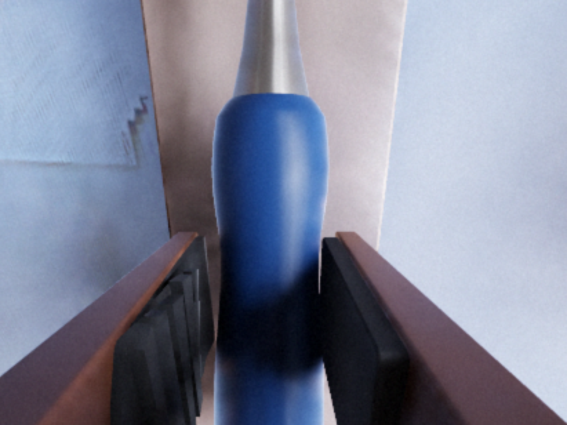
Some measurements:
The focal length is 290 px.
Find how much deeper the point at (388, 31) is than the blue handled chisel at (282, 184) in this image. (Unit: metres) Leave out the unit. 0.028
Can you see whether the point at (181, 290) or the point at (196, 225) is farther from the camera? point at (196, 225)
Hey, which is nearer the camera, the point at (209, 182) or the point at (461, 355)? point at (461, 355)
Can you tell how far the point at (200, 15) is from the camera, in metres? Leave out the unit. 0.070
